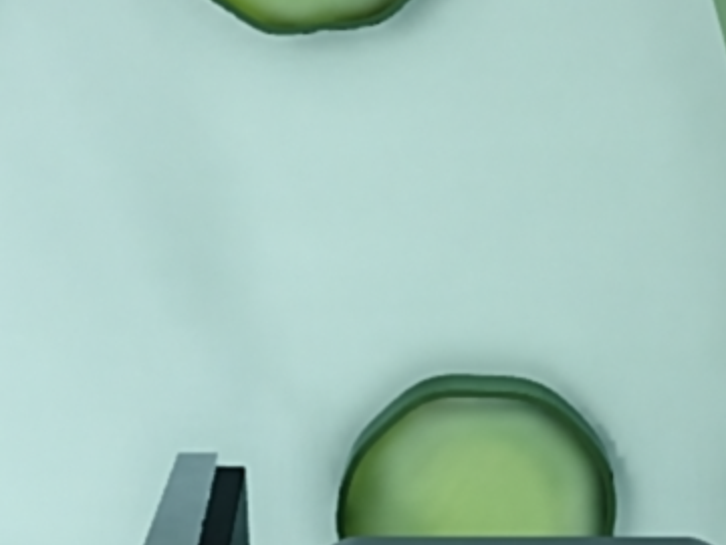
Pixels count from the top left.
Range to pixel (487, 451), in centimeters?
around 21.1 centimeters
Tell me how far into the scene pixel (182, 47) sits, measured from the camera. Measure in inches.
around 8.1 inches
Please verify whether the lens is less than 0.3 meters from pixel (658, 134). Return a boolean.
true
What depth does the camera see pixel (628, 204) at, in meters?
around 0.208 meters
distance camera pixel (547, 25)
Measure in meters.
around 0.203 meters
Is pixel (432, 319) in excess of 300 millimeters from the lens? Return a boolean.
false
